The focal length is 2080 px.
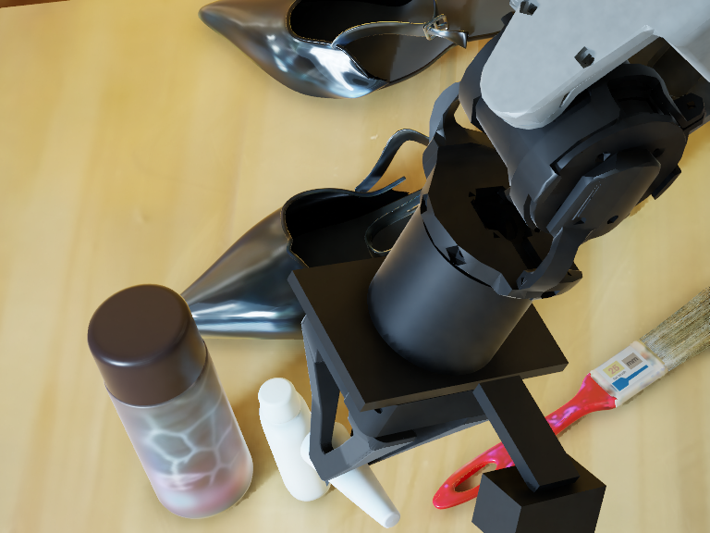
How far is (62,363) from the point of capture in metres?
1.084

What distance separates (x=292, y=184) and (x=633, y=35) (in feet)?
1.512

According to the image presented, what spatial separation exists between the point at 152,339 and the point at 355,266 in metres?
0.128

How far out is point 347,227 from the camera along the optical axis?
109.6cm

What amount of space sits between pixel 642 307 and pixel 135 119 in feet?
1.084

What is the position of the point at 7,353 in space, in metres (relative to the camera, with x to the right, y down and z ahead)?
(-0.183, 0.045, 1.097)

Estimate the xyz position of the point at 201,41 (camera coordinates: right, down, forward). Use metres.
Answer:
(-0.091, -0.133, 1.227)

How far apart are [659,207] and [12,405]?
348 millimetres

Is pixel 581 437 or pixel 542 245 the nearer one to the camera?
pixel 542 245

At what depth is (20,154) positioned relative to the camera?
3.920 ft

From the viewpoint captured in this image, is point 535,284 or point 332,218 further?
point 332,218

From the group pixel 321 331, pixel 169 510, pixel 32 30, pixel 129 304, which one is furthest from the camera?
pixel 32 30

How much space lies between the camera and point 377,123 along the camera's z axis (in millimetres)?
1153

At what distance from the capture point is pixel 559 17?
70.8 cm

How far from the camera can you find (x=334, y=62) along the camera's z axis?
1.147 m

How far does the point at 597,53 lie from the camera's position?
0.698 metres

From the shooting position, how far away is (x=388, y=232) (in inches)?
42.55
